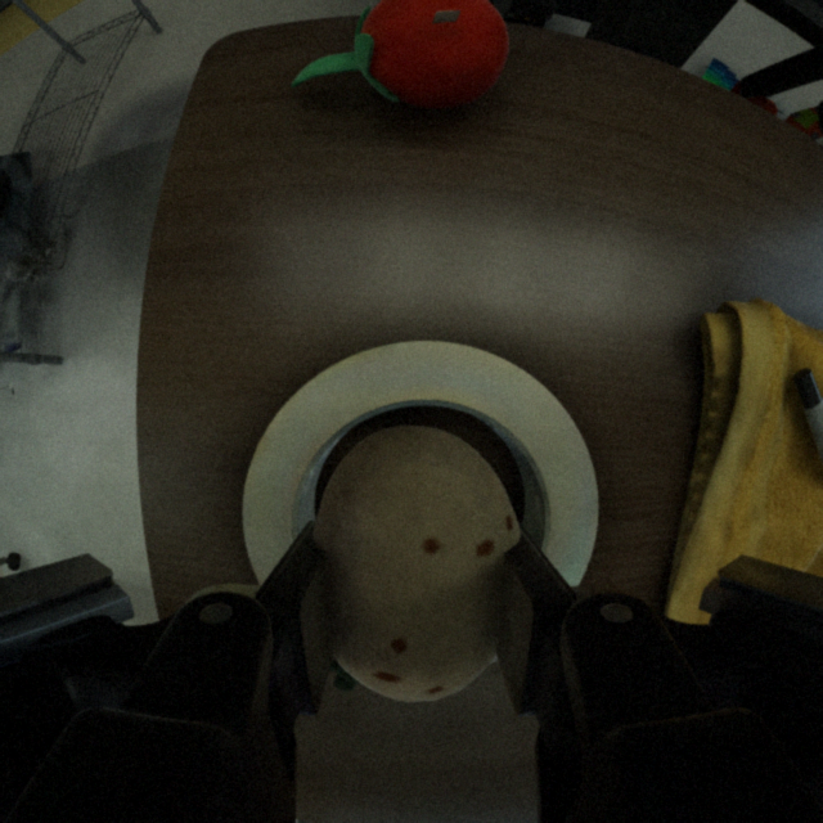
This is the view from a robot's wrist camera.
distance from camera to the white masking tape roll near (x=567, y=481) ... 12 cm
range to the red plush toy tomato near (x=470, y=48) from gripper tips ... 15 cm
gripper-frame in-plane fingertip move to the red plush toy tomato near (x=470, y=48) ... right 2 cm; up 15 cm
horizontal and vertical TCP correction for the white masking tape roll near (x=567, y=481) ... right 5 cm; up 1 cm
